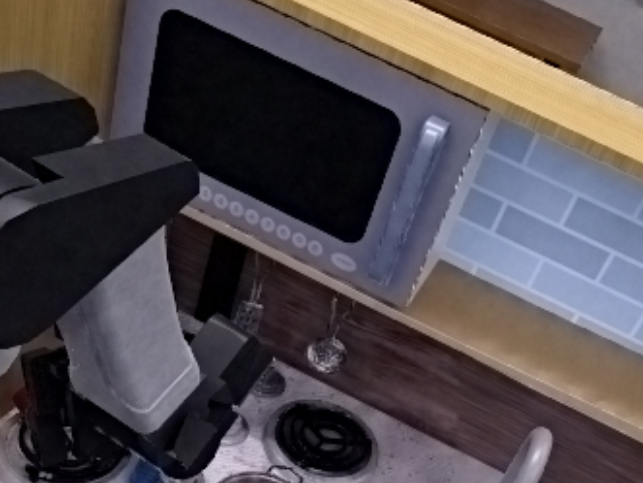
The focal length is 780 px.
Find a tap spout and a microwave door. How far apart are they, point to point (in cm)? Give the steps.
Tap spout: at (518, 480), depth ≈ 68.9 cm
Microwave door: at (359, 183), depth ≈ 66.5 cm
Gap in the image plane ≈ 29.2 cm
Depth gap = 68.9 - 66.5 = 2.4 cm
Distance = sqrt(gap in the image plane^2 + depth gap^2) = sqrt(29.2^2 + 2.4^2) = 29.3 cm
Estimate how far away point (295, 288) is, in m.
0.917
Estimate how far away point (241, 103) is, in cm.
66.2
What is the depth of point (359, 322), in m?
0.912
